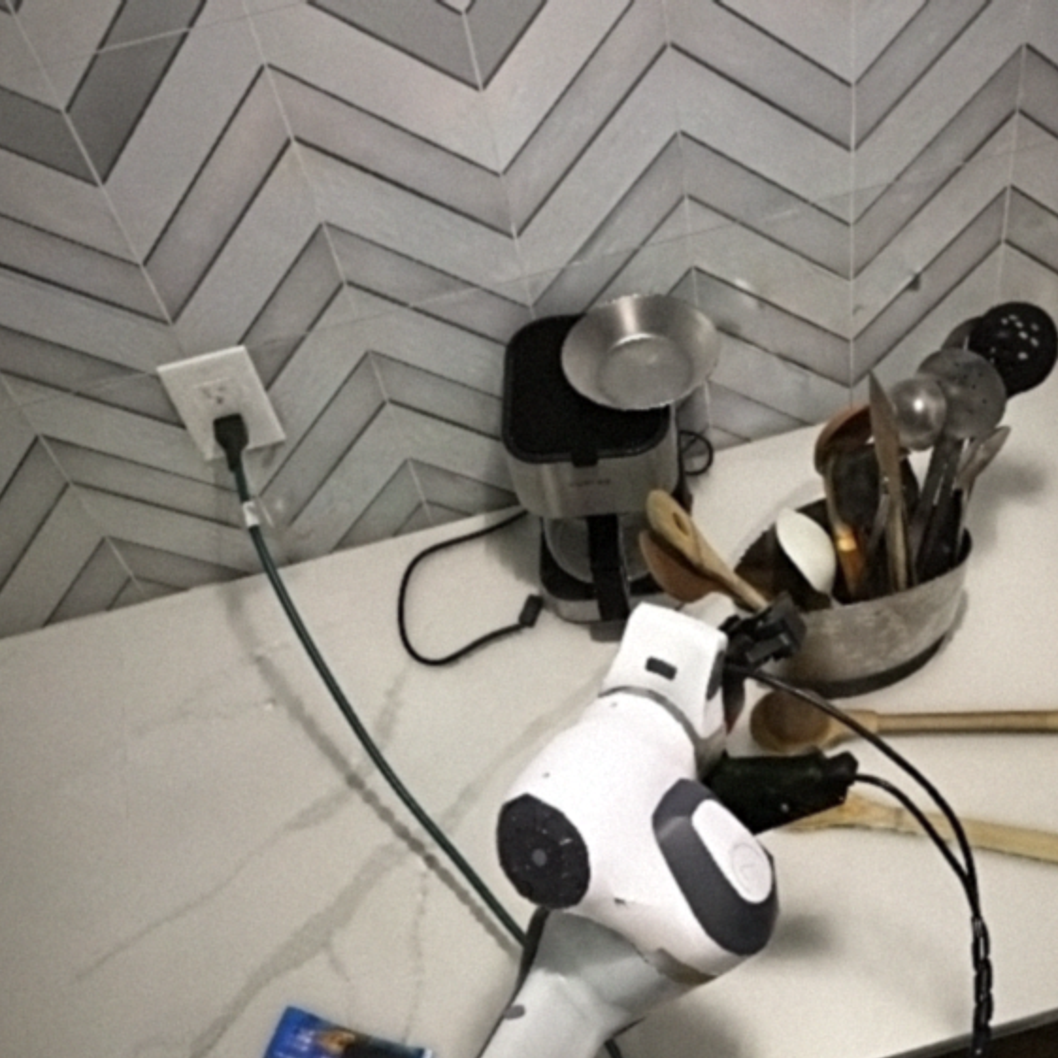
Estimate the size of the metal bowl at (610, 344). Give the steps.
Actual span ≈ 13.4 cm
Opposite edges: (562, 352), (719, 352)
Span in the image = 719 − 562 = 157 px
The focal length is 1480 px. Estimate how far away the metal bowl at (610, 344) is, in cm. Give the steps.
Distance = focal length × actual span / span in the image = 1480 × 13.4 / 157 = 126.3 cm
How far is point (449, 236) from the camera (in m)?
1.24
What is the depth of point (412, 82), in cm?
111.6
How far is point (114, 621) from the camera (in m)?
1.49
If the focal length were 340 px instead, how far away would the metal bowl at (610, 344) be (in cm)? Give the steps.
Distance = focal length × actual span / span in the image = 340 × 13.4 / 157 = 29.0 cm
